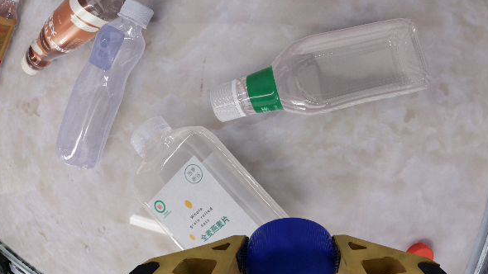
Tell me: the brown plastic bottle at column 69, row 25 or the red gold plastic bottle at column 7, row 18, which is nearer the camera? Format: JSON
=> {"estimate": "brown plastic bottle"}
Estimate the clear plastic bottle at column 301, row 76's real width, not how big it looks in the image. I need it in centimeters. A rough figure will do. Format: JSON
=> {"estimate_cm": 5}
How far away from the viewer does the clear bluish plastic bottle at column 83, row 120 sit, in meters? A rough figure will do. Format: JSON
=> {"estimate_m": 0.20}
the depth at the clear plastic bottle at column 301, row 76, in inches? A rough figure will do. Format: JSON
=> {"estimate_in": 7}
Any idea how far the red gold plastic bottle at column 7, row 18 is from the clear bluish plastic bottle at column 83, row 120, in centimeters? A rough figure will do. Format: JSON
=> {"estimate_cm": 31}
